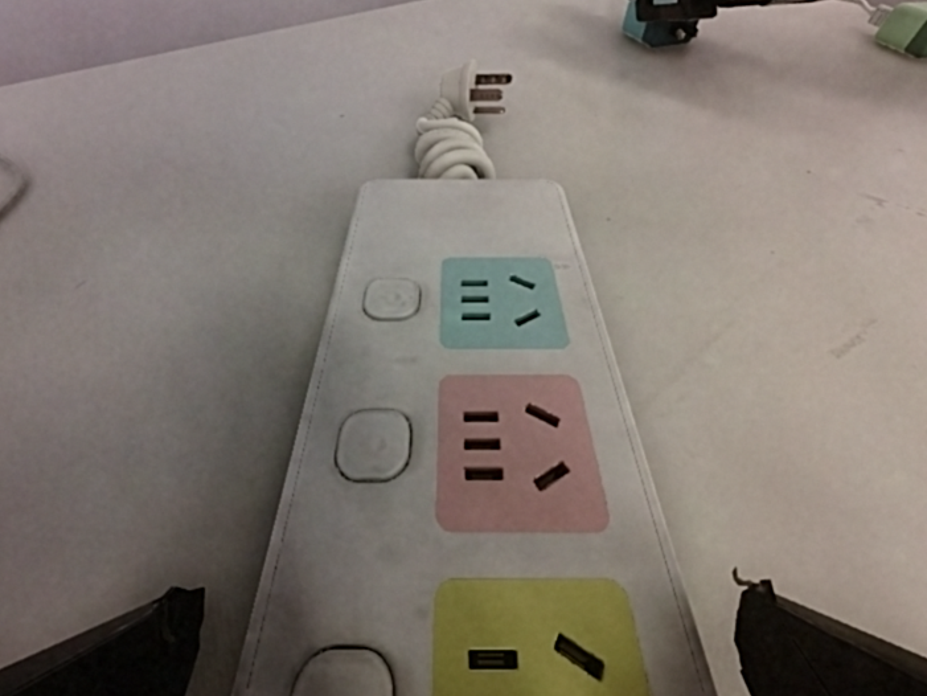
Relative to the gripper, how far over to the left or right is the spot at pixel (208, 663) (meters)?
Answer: 0.055m to the left to line up with the spot at pixel (208, 663).
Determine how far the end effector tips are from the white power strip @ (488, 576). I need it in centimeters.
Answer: 1.0cm away.
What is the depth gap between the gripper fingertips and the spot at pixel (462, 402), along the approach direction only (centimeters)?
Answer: 2.9cm ahead.
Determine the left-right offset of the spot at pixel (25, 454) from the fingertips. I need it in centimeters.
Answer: Probably 12.6cm to the left.
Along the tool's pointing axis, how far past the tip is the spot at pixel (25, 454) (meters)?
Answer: Something like 0.051m.
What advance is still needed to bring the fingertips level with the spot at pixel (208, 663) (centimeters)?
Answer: 2.0cm forward.
